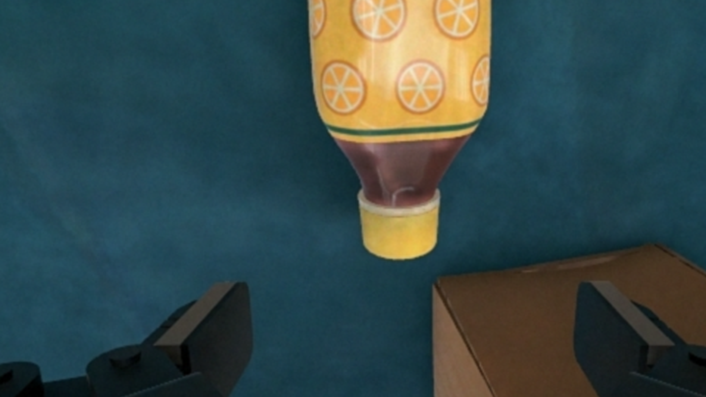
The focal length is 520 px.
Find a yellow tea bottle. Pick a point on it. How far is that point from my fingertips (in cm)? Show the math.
Where the fingertips would meet: pixel (413, 307), depth: about 14.3 cm
Yellow tea bottle: pixel (375, 22), depth: about 14.8 cm
Ahead = object depth - fingertip depth = 14.8 - 14.3 = 0.5 cm
Right of the fingertips: about -1.1 cm
Down from the fingertips: about -8.0 cm
Straight-line distance = sqrt(ahead^2 + right^2 + down^2) = sqrt(0.5^2 + (-1.1)^2 + (-8.0)^2) = 8.1 cm
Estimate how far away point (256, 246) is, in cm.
23.1
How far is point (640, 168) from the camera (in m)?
0.257
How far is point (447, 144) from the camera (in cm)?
17.4
